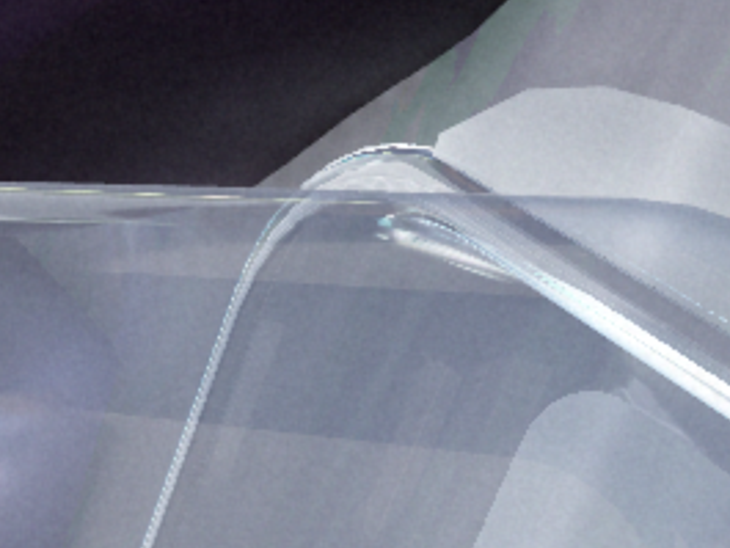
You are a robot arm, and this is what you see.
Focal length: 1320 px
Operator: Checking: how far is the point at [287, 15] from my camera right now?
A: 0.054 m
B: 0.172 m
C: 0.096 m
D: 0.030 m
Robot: B
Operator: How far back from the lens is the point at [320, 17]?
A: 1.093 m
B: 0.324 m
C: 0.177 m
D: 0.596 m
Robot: C
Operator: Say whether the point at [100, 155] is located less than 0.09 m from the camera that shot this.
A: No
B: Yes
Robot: A
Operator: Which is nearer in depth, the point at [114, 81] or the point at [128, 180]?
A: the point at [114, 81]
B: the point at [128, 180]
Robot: A
